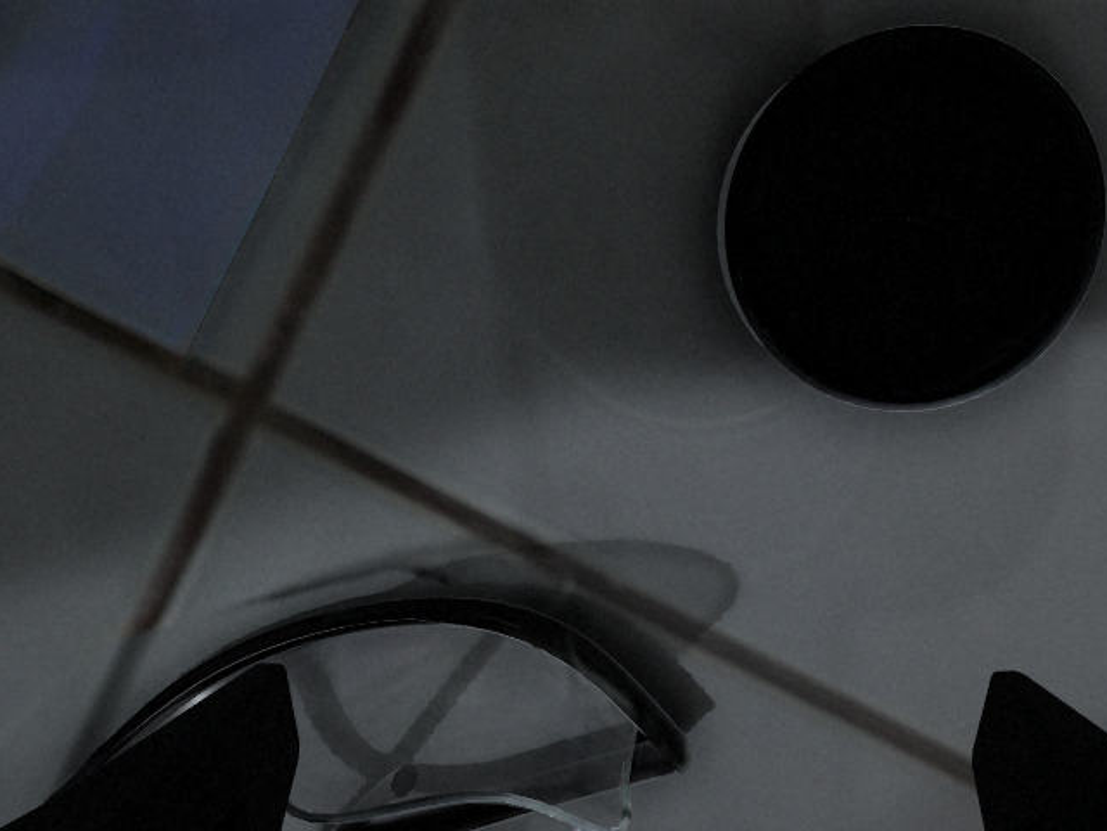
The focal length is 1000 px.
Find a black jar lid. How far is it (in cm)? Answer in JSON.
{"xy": [865, 210], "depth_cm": 18.3}
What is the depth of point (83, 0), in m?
0.176
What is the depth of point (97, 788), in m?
0.082
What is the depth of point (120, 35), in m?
0.177
